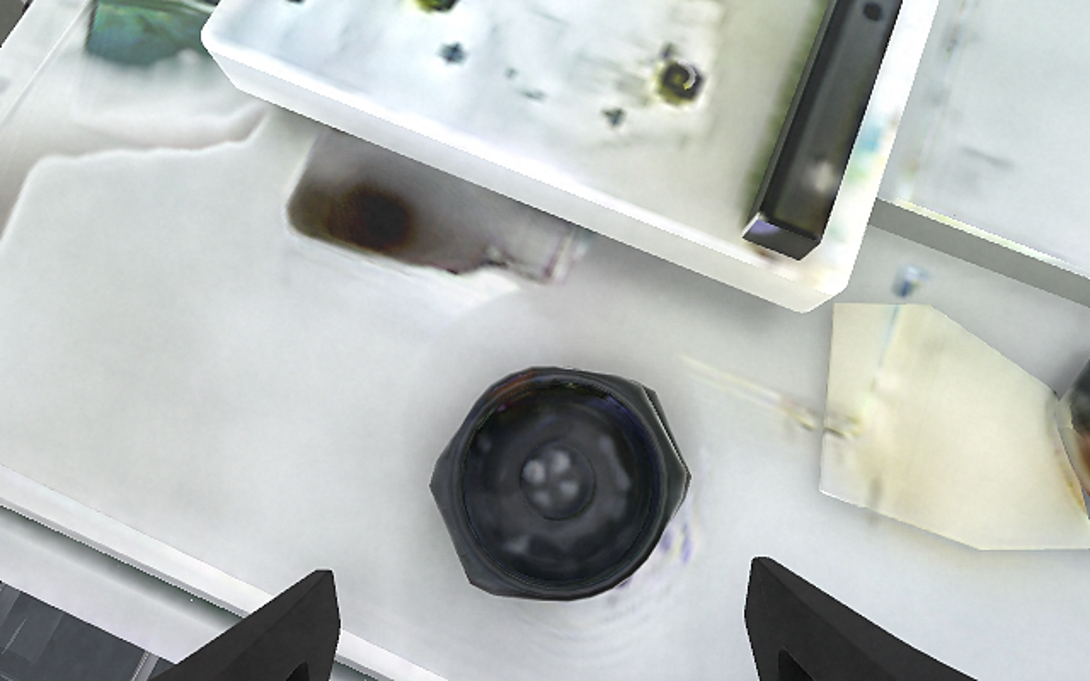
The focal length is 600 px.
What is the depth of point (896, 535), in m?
0.151
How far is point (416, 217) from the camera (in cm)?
17.0
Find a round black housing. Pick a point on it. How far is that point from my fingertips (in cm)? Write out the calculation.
Where the fingertips would meet: pixel (540, 592), depth ≈ 10.8 cm
Round black housing: pixel (557, 467), depth ≈ 13.8 cm
Ahead = object depth - fingertip depth = 13.8 - 10.8 = 3.0 cm
Right of the fingertips ≈ 0.4 cm
Down from the fingertips ≈ -1.6 cm
Straight-line distance = √(ahead² + right² + down²) = √(3.0² + 0.4² + (-1.6)²) = 3.4 cm
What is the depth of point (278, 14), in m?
0.137
